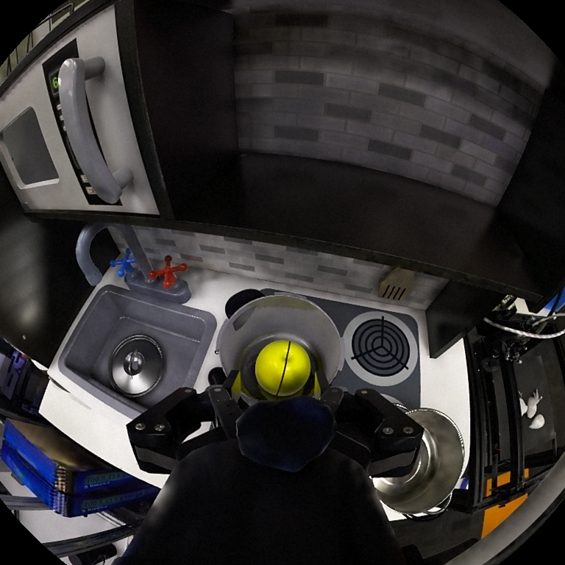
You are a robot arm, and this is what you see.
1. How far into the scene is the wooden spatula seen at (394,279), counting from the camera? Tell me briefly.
Along the camera's viewing axis, the wooden spatula seen at (394,279) is 303 mm out.
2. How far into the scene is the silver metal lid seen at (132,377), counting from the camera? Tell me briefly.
Along the camera's viewing axis, the silver metal lid seen at (132,377) is 335 mm out.
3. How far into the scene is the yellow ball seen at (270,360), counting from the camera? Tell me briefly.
Along the camera's viewing axis, the yellow ball seen at (270,360) is 237 mm out.
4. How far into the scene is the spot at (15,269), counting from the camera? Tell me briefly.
Along the camera's viewing axis, the spot at (15,269) is 193 mm out.
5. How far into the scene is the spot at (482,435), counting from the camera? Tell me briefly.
Along the camera's viewing axis, the spot at (482,435) is 248 mm out.
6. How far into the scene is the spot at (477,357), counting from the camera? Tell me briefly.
Along the camera's viewing axis, the spot at (477,357) is 347 mm out.
